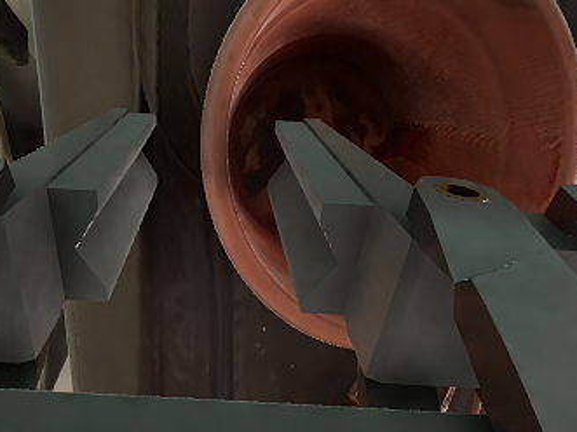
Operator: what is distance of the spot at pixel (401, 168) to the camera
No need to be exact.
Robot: 20 centimeters
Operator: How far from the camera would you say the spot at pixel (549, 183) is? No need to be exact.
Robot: 15 centimeters
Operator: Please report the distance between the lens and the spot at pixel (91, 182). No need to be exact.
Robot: 5 centimeters
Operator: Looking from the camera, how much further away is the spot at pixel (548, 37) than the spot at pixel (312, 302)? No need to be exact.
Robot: 8 centimeters
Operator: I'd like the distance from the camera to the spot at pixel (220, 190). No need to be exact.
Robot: 10 centimeters
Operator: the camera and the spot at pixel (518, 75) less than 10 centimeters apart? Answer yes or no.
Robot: no
